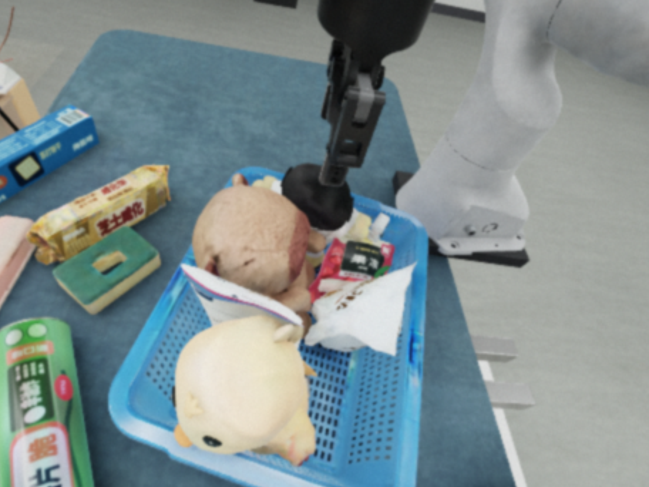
the green chips can at (30, 442) vs the pale yellow animal toy at (238, 402) depth delta:
5 centimetres
the surface at (599, 469) vs the white snack bag at (373, 301) depth delta:
86 centimetres
the blue biscuit box at (61, 131) vs the surface at (255, 194) depth delta:
19 centimetres
the surface at (488, 67) z-depth:
45 centimetres
the surface at (340, 423) camera range:
41 centimetres
real distance the surface at (224, 483) to the white snack bag at (373, 301):
24 centimetres
the surface at (224, 483) z-depth:
35 centimetres
nearer item, the surface at (272, 81) vs the surface at (437, 336):
the surface at (437, 336)
